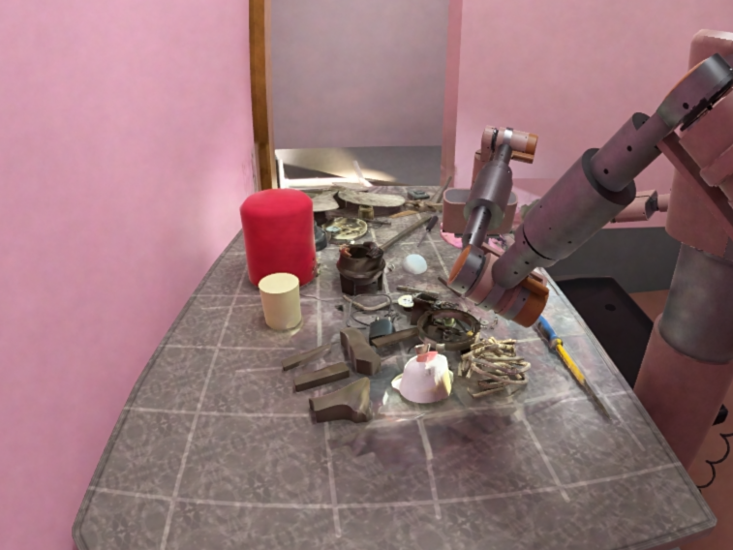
For this image, determine the depth of the dark brown motor at (362,271).
=> around 1.02 m
What's the distance from my viewpoint to the curved brown-grey block at (355,395)?
=> around 0.73 m
Say how much deeper the dirty fan blade assembly at (331,201) sits than the pale yellow cylinder at (280,291).
=> around 0.48 m
Straight-line distance, the red appliance housing at (265,219) to the dirty fan blade assembly at (331,201)?
=> around 0.42 m
Identify whichever of the red appliance housing at (265,219) and the brown curved block at (358,355) lies farther from the camera.
=> the red appliance housing
Determine the distance from the surface at (715,278) to the dark brown motor at (362,271).
=> around 0.66 m
Which is closest to the camera between the surface at (501,245) and the dark brown round housing at (427,334)?
=> the dark brown round housing at (427,334)
